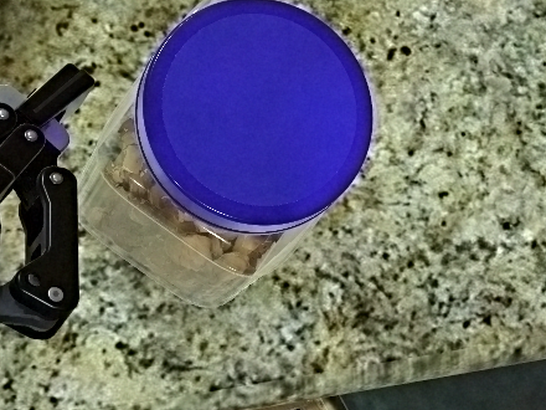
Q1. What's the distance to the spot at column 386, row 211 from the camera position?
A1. 0.89 metres

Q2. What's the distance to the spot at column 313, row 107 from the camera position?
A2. 0.70 metres

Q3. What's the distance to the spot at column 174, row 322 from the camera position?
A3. 0.84 metres

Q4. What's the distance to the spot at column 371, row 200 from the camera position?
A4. 0.89 metres

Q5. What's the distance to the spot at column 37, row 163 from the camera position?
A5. 0.55 metres

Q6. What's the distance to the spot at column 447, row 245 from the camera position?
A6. 0.89 metres

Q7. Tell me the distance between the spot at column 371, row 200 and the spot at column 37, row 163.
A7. 0.37 metres

